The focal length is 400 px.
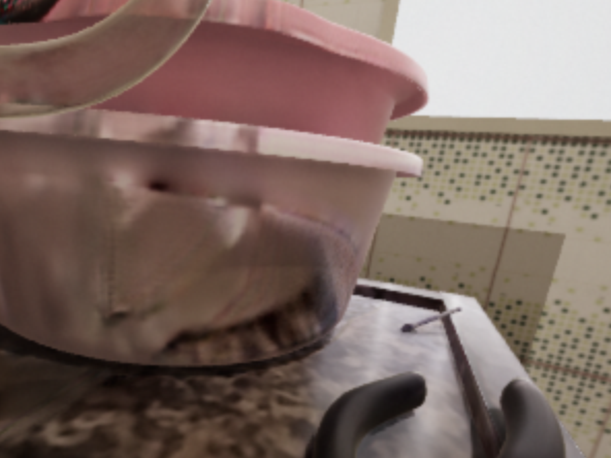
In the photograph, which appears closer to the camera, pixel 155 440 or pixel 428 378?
pixel 155 440

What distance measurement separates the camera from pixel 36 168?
105mm

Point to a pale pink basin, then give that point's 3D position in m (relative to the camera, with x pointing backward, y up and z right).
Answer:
(236,283), at (-0.129, -0.018, -0.025)

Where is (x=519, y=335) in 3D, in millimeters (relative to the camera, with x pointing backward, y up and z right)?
(-1246, -295, 535)

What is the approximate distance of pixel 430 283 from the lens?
50.15 inches

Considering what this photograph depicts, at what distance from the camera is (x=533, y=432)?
106mm

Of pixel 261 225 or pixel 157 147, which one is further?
pixel 261 225

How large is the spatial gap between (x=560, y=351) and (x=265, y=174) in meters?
1.326

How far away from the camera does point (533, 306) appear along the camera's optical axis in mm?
1234

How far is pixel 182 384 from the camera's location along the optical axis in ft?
0.424

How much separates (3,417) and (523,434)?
13.3 centimetres

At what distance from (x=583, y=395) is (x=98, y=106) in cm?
142.5

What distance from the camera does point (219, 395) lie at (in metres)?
0.128

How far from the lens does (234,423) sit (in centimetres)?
11.4

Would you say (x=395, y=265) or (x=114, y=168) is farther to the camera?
(x=395, y=265)

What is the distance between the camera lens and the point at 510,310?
124.4 centimetres

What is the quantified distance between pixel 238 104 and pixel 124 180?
0.042 meters

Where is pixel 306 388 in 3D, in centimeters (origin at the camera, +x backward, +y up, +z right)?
(-14.5, -5.8, -0.2)
